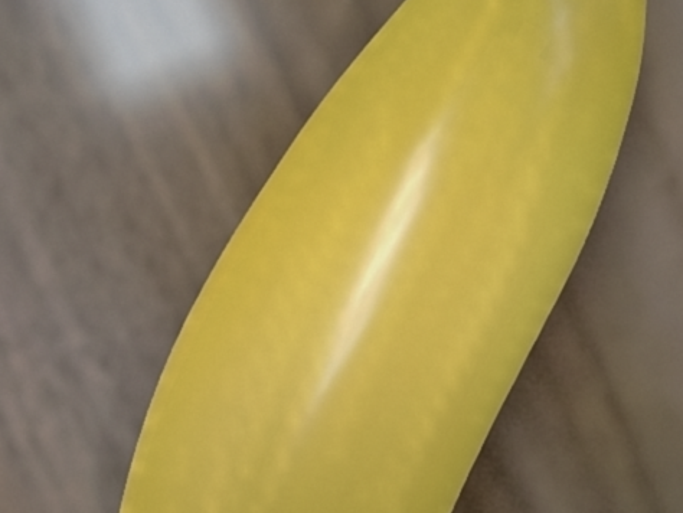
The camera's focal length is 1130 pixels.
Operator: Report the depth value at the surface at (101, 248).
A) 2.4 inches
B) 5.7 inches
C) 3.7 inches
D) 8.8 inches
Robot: B
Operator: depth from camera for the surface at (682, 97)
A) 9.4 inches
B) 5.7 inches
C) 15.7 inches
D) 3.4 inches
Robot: B
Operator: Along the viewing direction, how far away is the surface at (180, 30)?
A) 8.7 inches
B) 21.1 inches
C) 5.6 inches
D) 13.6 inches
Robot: C
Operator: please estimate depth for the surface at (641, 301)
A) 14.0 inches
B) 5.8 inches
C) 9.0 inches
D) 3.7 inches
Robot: B
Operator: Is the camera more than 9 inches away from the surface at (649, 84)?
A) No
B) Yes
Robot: A
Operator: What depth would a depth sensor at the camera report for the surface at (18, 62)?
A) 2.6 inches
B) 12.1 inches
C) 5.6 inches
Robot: C
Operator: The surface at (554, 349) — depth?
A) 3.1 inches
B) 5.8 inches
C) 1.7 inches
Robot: B
